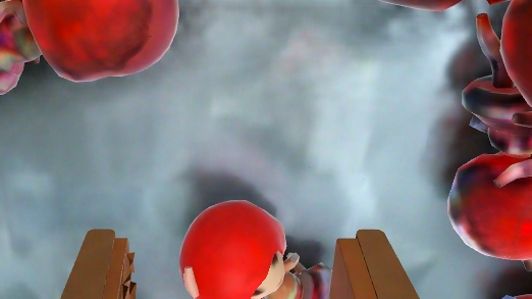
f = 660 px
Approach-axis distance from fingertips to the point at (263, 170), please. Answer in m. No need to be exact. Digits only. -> 0.02
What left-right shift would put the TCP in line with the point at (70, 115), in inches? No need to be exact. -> left 1
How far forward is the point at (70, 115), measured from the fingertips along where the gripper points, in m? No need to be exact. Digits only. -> 0.02
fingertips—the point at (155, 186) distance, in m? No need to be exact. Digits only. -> 0.03
